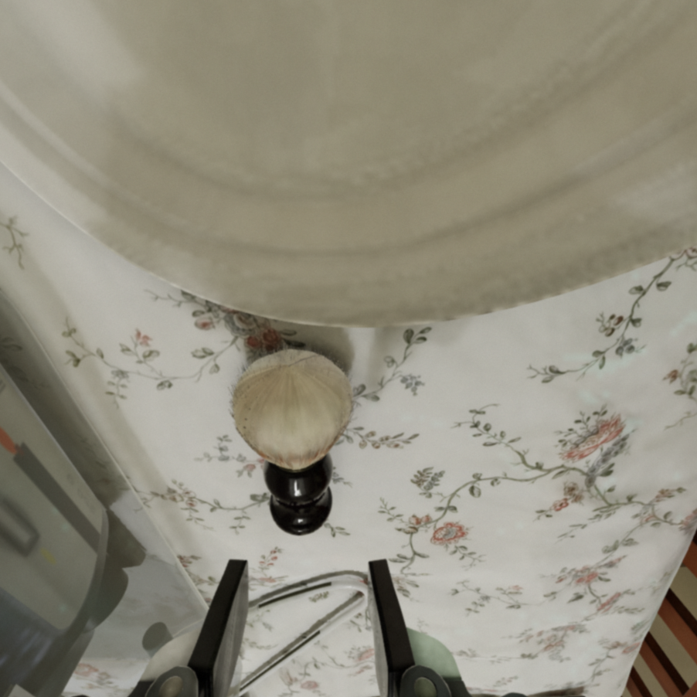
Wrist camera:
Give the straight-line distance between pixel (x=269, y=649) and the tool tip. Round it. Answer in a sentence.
The gap between the jaw tips and pixel (x=269, y=649) is about 34 cm.

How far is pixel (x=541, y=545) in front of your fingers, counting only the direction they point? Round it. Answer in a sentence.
Measured along the approach axis, the fingertips are short of pixel (x=541, y=545) by 10 cm.

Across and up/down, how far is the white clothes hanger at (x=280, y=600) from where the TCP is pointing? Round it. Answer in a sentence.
Relative to where the gripper currently aims, the white clothes hanger at (x=280, y=600) lies 4 cm left and 16 cm down.

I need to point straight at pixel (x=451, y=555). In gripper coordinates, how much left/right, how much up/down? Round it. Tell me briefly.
The gripper should go 10 cm right and 7 cm down.

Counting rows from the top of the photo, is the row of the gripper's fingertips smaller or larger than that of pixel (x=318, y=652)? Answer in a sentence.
The row number is smaller for the gripper's fingertips.

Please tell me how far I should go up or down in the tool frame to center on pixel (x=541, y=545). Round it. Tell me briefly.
The gripper should go 6 cm down.

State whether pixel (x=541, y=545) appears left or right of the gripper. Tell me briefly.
To grasp pixel (x=541, y=545), the jaws have to slide right.

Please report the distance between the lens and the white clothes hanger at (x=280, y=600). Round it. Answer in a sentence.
The scene depth at the white clothes hanger at (x=280, y=600) is 29 cm.

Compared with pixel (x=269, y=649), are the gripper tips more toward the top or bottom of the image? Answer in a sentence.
The gripper tips are closer to the top edge than pixel (x=269, y=649).

